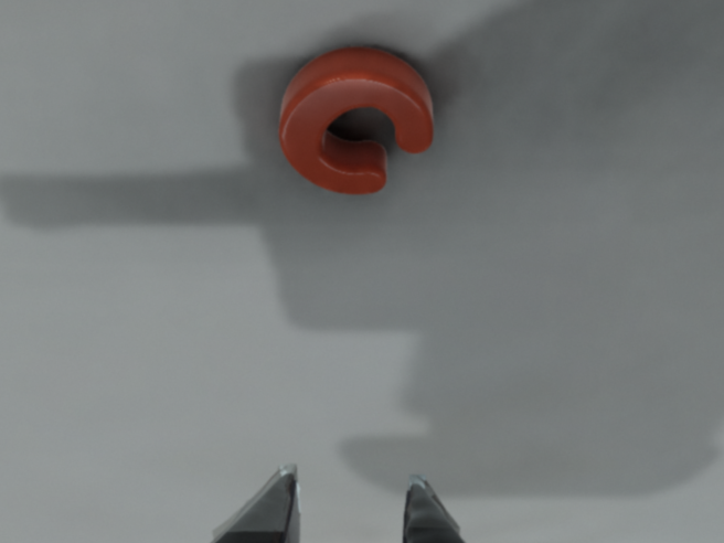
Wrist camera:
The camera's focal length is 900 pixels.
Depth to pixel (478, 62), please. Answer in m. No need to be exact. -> The camera is 0.13 m from pixel (478, 62).
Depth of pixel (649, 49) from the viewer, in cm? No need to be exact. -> Close to 13 cm.
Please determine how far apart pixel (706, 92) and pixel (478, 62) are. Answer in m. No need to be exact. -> The distance is about 0.04 m.
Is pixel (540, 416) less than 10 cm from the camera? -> No.
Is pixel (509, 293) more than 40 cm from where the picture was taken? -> No.
